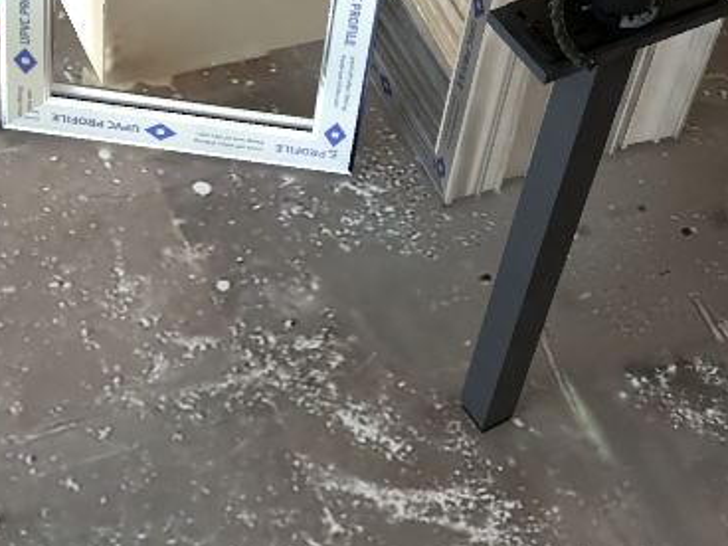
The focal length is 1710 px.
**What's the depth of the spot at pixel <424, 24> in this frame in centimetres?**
226

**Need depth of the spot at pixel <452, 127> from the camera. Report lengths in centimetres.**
204

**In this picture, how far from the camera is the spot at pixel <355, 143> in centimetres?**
209

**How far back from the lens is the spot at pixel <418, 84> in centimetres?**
221

